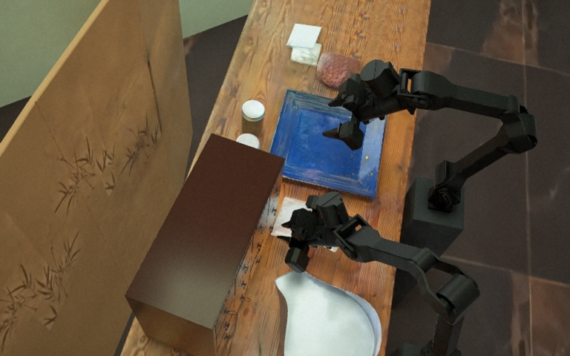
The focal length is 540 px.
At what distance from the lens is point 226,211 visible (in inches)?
43.01

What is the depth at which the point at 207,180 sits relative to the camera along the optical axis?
1126mm

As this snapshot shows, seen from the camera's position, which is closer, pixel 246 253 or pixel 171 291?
pixel 171 291

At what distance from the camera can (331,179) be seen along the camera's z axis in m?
1.482

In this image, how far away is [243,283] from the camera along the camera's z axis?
1.169 m

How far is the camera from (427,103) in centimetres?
111.0

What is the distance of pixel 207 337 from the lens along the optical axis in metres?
1.035

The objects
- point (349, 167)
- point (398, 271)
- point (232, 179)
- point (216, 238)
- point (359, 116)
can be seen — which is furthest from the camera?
point (398, 271)

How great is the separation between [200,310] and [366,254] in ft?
1.196

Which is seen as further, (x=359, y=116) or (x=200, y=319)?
(x=359, y=116)

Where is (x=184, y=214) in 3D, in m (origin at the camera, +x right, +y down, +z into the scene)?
(-0.203, 0.074, 1.081)

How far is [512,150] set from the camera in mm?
1198

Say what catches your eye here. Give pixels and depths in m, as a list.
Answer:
- dark wooden drawer cabinet (182, 285): 1.006 m
- glass jar (257, 131): 1.528 m

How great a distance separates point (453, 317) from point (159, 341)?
0.664m

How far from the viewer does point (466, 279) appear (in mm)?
964

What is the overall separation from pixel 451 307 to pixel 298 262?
1.282ft

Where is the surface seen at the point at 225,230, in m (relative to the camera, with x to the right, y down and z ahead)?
(-0.118, 0.105, 1.071)

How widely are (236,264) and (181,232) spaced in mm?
128
